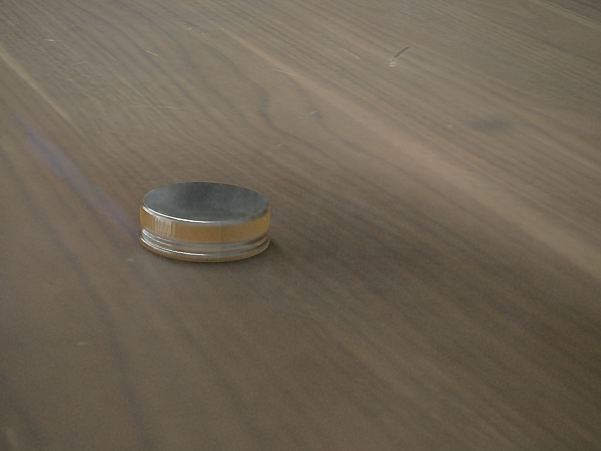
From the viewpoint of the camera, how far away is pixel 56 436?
440mm

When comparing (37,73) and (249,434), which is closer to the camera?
(249,434)

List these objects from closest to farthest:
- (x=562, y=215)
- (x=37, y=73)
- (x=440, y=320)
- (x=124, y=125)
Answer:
(x=440, y=320)
(x=562, y=215)
(x=124, y=125)
(x=37, y=73)

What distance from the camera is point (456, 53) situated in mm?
820

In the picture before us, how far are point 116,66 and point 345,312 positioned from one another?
276mm

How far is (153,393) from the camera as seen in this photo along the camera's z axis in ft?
1.529

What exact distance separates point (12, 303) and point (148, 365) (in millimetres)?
56

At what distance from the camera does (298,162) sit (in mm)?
655

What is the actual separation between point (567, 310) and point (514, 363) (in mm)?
45

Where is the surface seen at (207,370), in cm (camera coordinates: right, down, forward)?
(-2.4, 3.7, 48.1)

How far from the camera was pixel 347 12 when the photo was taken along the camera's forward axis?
0.887 meters

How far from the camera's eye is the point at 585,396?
0.477 metres

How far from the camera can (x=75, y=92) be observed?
728 mm

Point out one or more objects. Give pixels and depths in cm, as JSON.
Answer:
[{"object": "small silver round tin", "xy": [218, 236], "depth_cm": 55.4}]

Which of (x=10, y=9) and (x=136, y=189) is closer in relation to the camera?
(x=136, y=189)

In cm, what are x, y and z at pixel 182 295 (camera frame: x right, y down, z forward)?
(-3.3, 2.0, 53.0)

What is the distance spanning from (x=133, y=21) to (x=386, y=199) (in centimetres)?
26.1

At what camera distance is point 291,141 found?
2.230ft
